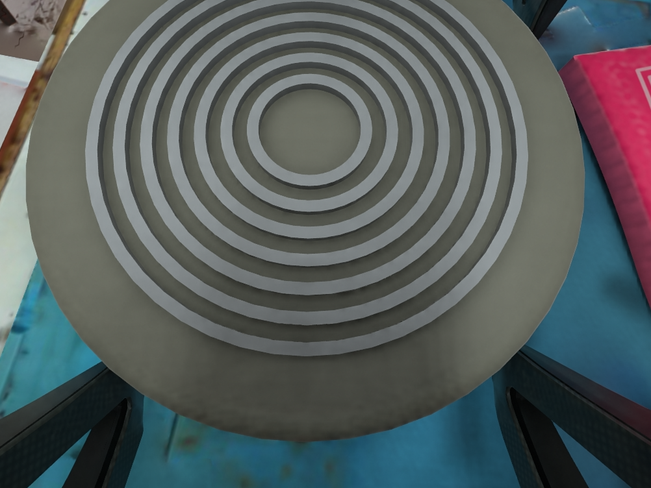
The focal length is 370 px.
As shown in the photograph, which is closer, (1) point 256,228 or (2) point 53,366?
(1) point 256,228

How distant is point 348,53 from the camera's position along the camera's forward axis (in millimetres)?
84

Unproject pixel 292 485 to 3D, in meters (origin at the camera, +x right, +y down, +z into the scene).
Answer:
(-0.010, 0.074, 0.112)

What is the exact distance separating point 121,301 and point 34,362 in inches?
3.10

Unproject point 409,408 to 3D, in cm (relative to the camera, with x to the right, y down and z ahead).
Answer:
(1.5, 3.0, 6.7)

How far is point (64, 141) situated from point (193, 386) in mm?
58

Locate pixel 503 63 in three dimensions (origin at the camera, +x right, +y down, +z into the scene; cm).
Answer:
(4.1, -4.2, 8.4)

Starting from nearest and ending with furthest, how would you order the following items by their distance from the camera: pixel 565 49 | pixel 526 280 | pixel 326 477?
1. pixel 526 280
2. pixel 326 477
3. pixel 565 49

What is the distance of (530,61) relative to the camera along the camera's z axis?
0.277 feet

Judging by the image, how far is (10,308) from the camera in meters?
0.124

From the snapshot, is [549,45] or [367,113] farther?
[549,45]

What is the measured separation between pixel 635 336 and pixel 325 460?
0.112m

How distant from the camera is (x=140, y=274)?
0.227 ft

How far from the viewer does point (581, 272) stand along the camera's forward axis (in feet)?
0.424

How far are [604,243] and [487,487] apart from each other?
93mm

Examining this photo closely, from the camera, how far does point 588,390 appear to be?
71mm

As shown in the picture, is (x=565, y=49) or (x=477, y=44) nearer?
(x=477, y=44)

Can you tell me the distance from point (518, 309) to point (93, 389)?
87 mm

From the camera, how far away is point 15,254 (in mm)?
129

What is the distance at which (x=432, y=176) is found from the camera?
7.5 cm

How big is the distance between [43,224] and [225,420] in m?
0.053

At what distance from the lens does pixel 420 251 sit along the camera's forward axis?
71 millimetres

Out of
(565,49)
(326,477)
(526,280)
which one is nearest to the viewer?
(526,280)
